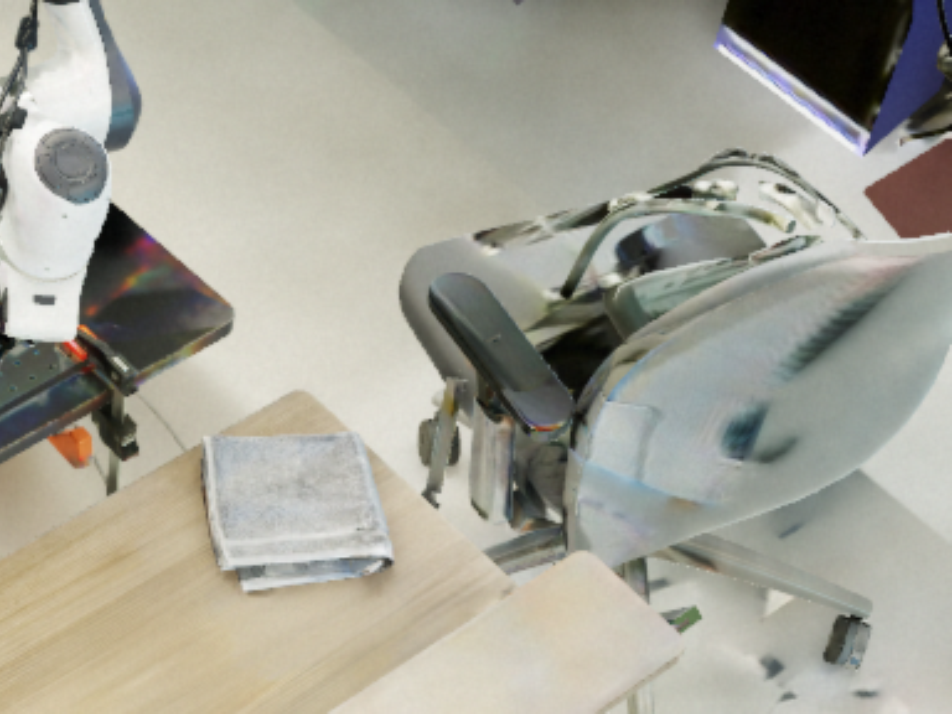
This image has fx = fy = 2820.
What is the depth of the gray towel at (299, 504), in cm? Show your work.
Actual span ≈ 17.8 cm
Endpoints: (206, 516), (379, 494)
Apparent span = √((379 - 206)² + (516 - 494)²) = 174 px
Distance = focal length · actual span / apparent span = 2820 · 17.8 / 174 = 288.5 cm
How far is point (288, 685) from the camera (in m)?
2.727
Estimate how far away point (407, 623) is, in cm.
279.6
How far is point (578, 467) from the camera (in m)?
3.174
